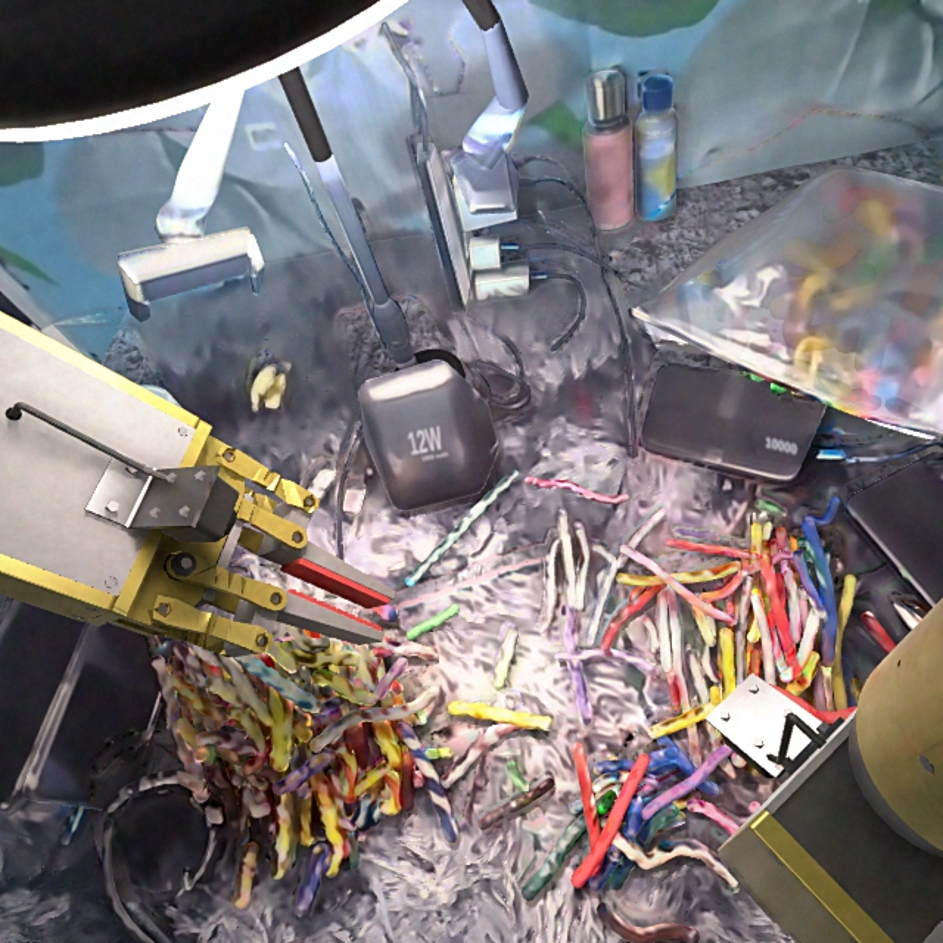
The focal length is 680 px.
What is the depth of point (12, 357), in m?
0.260
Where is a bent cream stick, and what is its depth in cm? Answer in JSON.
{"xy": [641, 858], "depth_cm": 35.0}
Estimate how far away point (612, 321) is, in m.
0.570
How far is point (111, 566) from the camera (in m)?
0.264
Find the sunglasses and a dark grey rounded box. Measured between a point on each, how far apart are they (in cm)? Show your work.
Sunglasses: at (153, 850), depth ≈ 40.1 cm
Dark grey rounded box: at (444, 451), depth ≈ 48.7 cm
Difference across the image ≈ 29.2 cm
Depth difference = 48.7 - 40.1 = 8.6 cm
Distance = √(difference across the image² + depth difference²) = √(29.2² + 8.6²) = 30.4 cm
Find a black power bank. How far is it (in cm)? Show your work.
Pixel: (724, 438)
Edge pixels: (648, 400), (811, 441)
Size in pixels = √((811 - 648)² + (441 - 400)²) = 168 px
Physical size ≈ 11.2 cm
Distance = focal length · physical size / size in pixels = 680 · 11.2 / 168 = 45.3 cm
